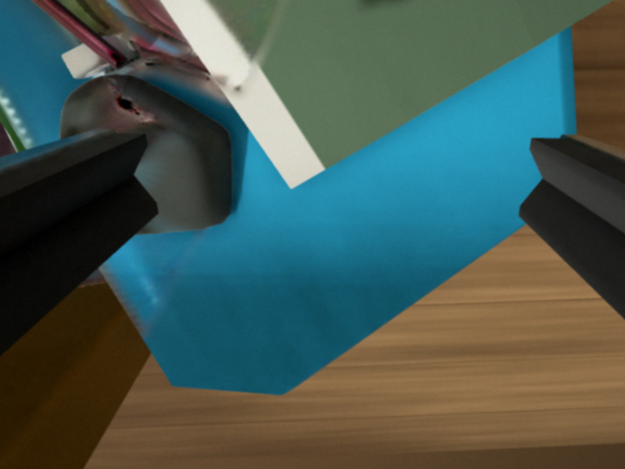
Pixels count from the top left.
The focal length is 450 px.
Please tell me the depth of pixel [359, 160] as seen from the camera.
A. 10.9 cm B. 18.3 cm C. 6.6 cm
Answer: B.
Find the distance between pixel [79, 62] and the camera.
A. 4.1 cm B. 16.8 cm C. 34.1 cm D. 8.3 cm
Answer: B.
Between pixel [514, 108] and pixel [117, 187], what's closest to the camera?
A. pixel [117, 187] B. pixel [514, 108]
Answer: A.
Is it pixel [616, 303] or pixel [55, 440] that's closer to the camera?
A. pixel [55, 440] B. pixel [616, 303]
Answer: B.
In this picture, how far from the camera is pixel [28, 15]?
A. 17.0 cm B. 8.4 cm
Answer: A.
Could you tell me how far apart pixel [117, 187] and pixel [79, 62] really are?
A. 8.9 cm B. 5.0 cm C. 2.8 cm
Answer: A.
